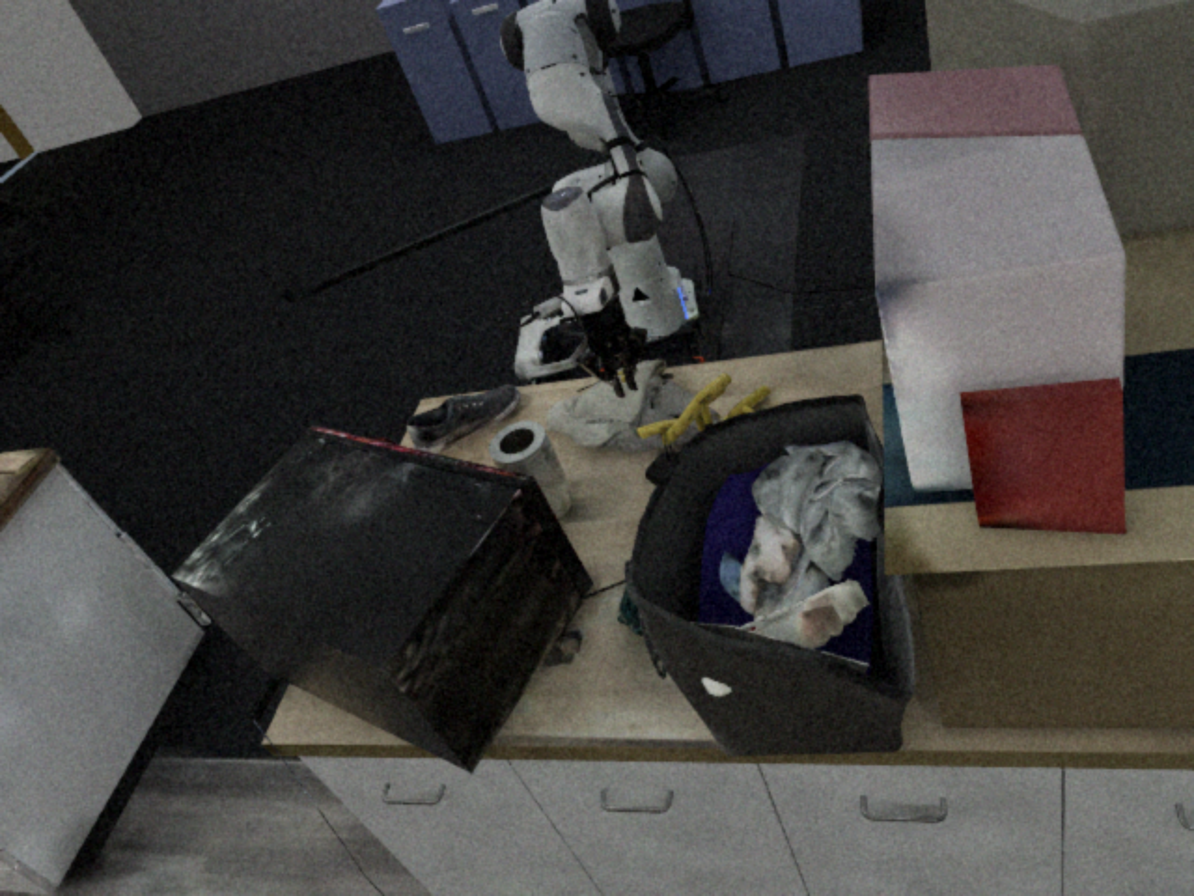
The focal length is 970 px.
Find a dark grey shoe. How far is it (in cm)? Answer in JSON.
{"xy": [485, 406], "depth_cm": 191.6}
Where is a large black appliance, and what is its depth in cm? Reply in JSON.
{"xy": [372, 611], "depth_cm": 124.8}
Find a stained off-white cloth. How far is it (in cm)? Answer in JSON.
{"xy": [777, 564], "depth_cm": 114.7}
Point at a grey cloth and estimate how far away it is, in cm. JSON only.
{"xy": [825, 495], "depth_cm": 114.4}
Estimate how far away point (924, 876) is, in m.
1.439
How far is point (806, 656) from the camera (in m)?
0.972
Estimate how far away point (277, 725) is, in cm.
153.7
